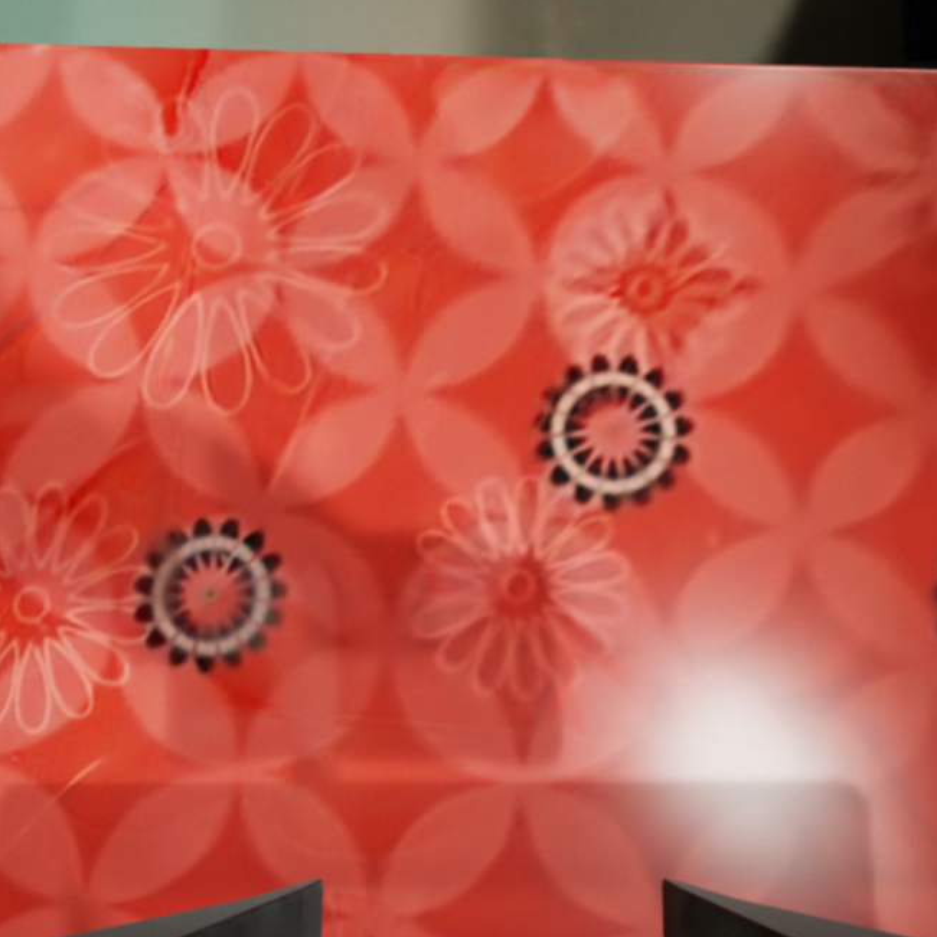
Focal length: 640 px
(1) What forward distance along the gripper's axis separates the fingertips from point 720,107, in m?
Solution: Around 0.064 metres to go.
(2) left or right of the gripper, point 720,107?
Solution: Going by the photo, right.
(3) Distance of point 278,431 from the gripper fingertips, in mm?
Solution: Around 160 millimetres, I'd say.
